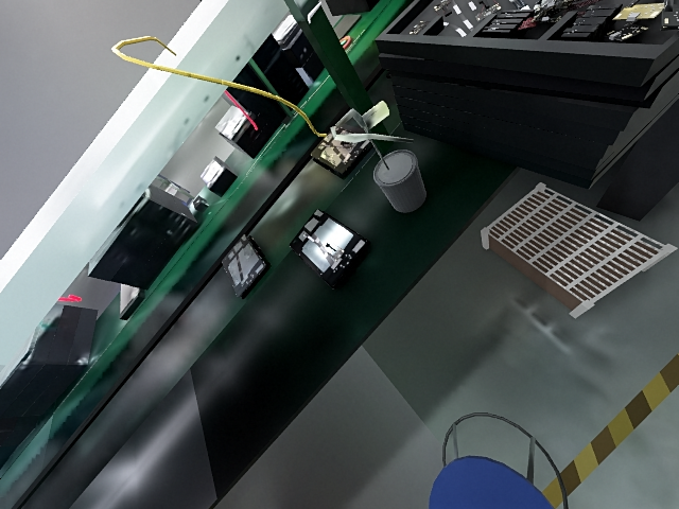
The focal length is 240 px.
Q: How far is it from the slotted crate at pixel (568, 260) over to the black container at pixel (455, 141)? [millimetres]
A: About 670 millimeters.
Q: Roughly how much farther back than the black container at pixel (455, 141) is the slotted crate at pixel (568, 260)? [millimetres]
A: About 255 millimeters.
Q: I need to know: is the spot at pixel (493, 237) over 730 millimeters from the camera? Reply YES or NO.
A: YES.
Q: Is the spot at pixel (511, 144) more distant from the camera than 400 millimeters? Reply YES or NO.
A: YES.
